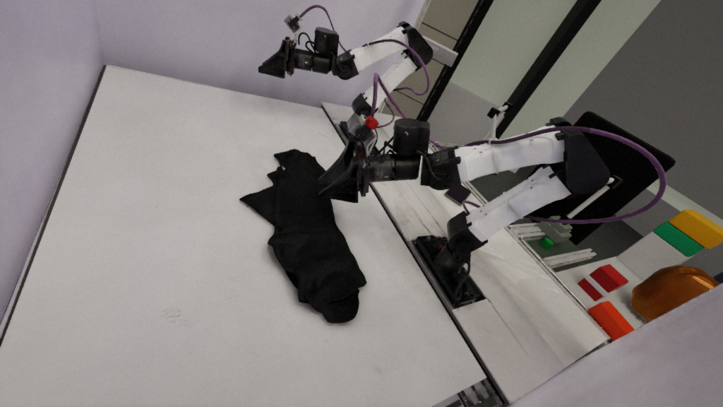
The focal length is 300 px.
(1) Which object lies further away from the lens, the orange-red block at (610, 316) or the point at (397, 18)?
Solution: The more distant is the point at (397, 18).
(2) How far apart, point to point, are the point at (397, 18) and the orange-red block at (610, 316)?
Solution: Approximately 124.9 cm.
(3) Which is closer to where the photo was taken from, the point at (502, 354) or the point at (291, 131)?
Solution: The point at (502, 354).
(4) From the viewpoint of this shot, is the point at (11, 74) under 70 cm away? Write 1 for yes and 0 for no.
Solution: 1
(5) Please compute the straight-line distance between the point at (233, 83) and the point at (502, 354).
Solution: They're about 121.3 cm apart.
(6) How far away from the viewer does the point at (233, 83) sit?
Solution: 112.3 cm or so.
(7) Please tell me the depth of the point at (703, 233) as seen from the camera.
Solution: 106.2 cm from the camera.
